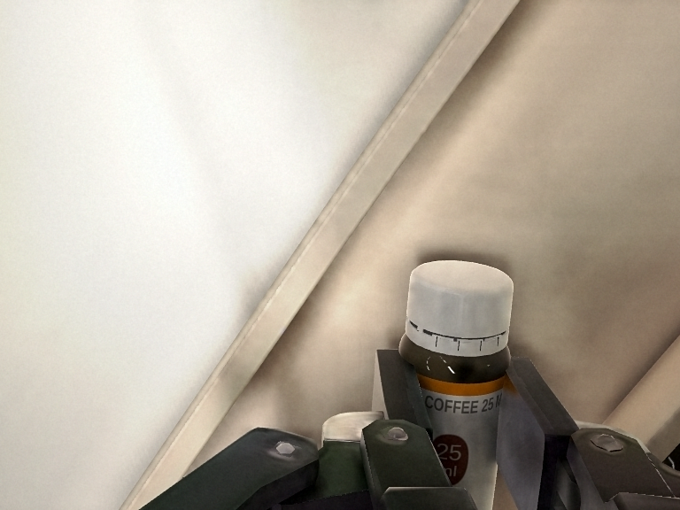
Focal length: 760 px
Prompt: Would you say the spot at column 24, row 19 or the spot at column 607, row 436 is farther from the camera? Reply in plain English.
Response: The farther one is the spot at column 24, row 19.

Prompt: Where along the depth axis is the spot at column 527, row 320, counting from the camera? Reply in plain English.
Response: About 18.6 centimetres from the camera.

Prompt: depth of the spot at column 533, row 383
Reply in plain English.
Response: Roughly 15.4 centimetres.

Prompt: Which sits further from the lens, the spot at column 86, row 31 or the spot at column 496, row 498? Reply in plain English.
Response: The spot at column 496, row 498 is deeper.

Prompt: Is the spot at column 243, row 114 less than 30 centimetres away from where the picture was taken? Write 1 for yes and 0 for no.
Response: 1

